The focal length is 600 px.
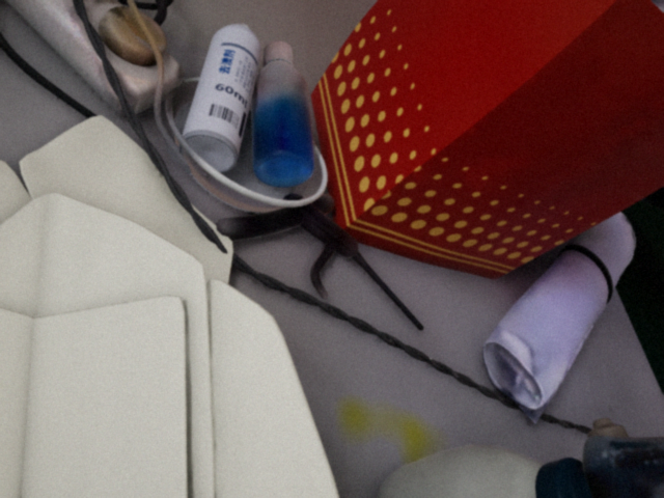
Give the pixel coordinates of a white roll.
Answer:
[551,344]

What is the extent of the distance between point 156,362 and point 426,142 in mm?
245

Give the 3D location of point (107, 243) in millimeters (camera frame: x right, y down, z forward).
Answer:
(-105, -3, 282)

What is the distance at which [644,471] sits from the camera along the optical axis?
25.9cm

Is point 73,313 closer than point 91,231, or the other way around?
point 73,313

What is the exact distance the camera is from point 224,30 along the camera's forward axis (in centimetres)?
44.2

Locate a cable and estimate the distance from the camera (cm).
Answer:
[181,162], 40.4 cm

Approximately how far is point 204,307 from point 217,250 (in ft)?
0.455

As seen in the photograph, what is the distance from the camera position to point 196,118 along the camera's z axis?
0.392 m

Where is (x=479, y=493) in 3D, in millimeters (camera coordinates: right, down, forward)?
(76, 126, 312)

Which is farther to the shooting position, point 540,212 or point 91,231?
point 540,212

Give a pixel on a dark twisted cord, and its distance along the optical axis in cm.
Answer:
(243, 267), 38.6 cm

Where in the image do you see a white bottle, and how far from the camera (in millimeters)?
(237, 61), 425 millimeters

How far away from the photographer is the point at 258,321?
232 mm

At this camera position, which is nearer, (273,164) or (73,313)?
(73,313)

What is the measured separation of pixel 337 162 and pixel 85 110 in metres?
0.194

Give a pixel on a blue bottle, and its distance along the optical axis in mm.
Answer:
(277, 158), 414 mm

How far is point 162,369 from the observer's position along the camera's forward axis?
0.771ft

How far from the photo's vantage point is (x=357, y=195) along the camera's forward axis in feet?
1.502

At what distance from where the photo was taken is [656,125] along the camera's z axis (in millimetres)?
392

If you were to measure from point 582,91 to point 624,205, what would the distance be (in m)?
0.164

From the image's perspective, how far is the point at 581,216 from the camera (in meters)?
0.491
